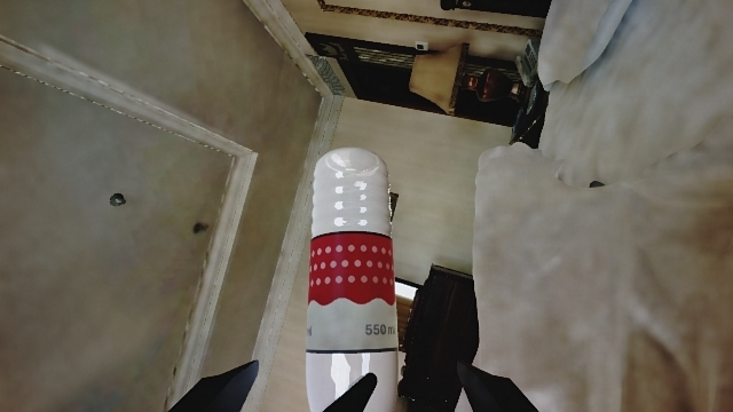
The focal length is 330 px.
**Which is the closer of the two, the pillow at (x=594, y=26) or the white bottle at (x=338, y=331)?**
The white bottle

**the depth at the surface at (x=676, y=98)?**
581mm

**distance from camera to the surface at (x=60, y=22)?**
1302mm

**How far away does the surface at (x=593, y=371) sit from the point where this was shot?**
329mm

**Which has more distance from the camera: the surface at (x=522, y=301) or the surface at (x=599, y=223)?**
The surface at (x=522, y=301)

**what's the real distance the white bottle at (x=338, y=331) to the pillow at (x=594, y=26)**
1086mm

